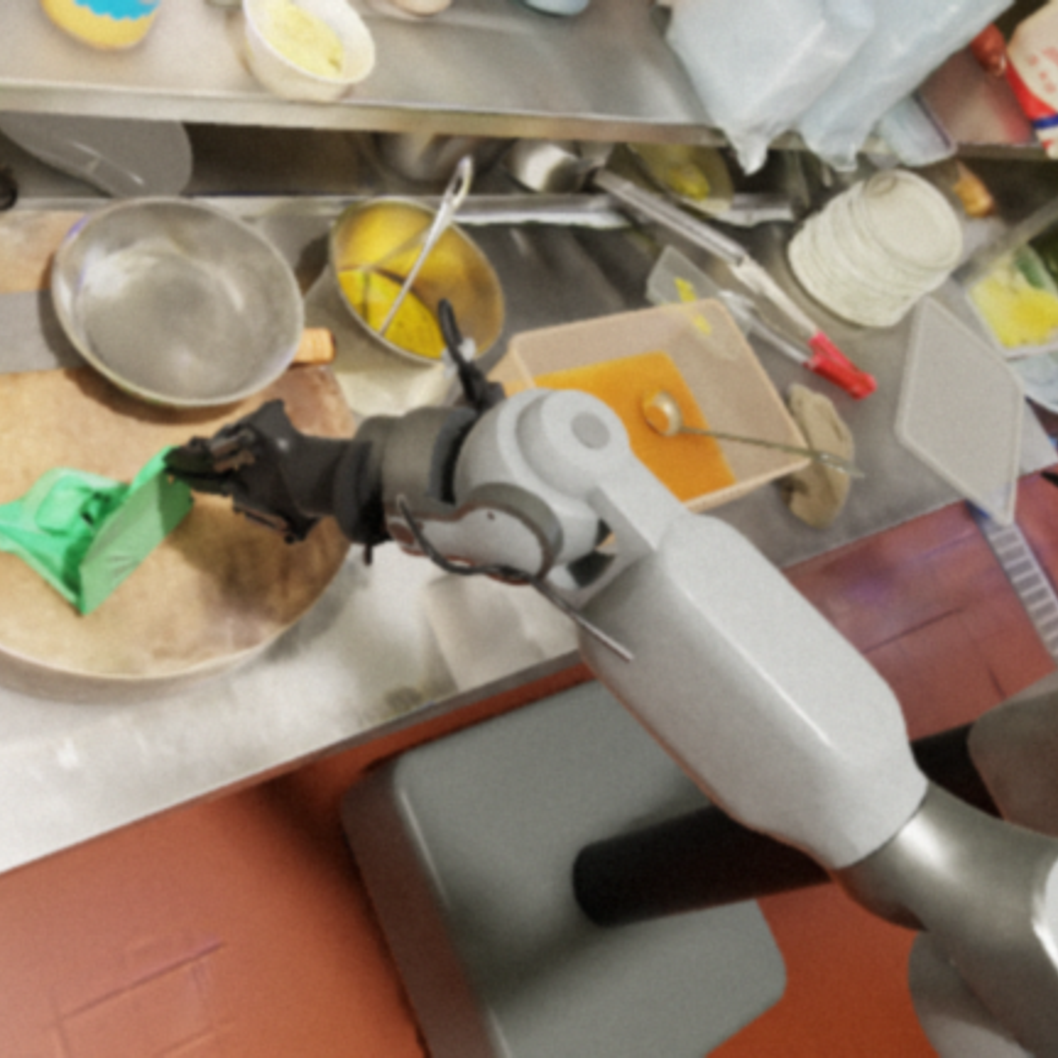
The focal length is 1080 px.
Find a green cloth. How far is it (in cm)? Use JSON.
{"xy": [57, 537], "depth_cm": 80.6}
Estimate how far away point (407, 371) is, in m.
1.06
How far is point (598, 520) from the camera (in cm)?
55.7
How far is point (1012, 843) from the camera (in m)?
0.52
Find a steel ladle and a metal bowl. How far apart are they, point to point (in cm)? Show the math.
Steel ladle: pixel (434, 233), depth ≈ 112.6 cm
Metal bowl: pixel (204, 304), depth ≈ 93.7 cm
Offset across the image ≈ 22.7 cm
Depth offset = 112.6 - 93.7 = 18.9 cm
Distance = √(offset across the image² + depth offset²) = √(22.7² + 18.9²) = 29.5 cm
